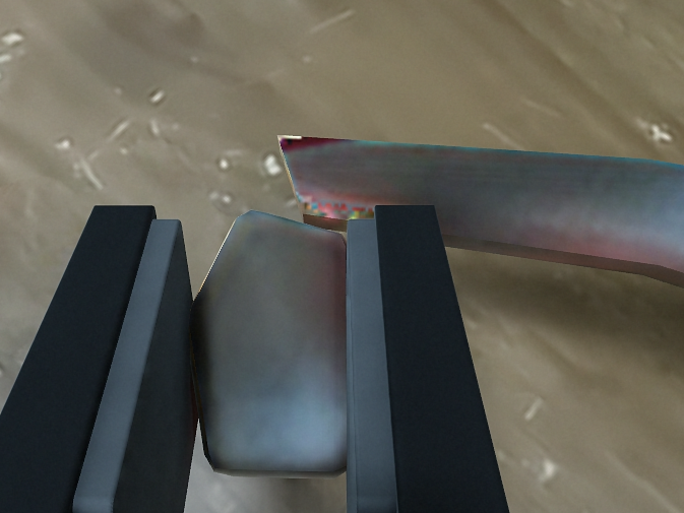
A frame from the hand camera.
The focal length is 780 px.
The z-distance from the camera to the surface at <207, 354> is 0.09 m.
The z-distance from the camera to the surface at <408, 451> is 0.06 m.
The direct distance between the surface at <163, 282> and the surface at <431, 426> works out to 0.03 m.
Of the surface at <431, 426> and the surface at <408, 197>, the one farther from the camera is the surface at <408, 197>.
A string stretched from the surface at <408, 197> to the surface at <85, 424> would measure 0.06 m.
